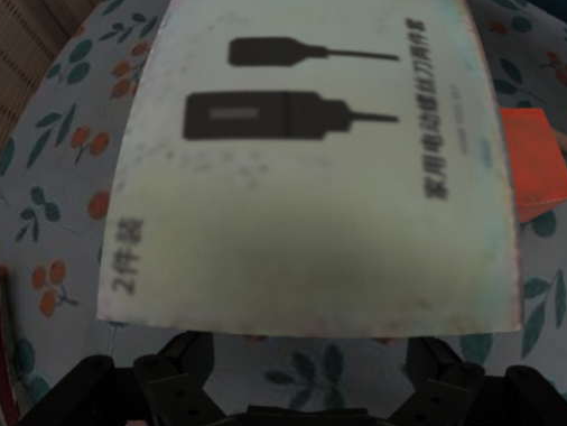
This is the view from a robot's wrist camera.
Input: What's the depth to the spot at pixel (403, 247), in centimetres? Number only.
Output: 11.3
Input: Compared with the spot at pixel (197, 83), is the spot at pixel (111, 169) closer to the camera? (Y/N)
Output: N
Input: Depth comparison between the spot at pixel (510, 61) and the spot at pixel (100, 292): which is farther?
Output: spot at pixel (510, 61)
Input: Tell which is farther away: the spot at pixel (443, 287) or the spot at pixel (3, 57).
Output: spot at pixel (3, 57)
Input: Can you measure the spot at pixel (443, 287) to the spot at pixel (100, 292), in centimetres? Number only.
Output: 12.8
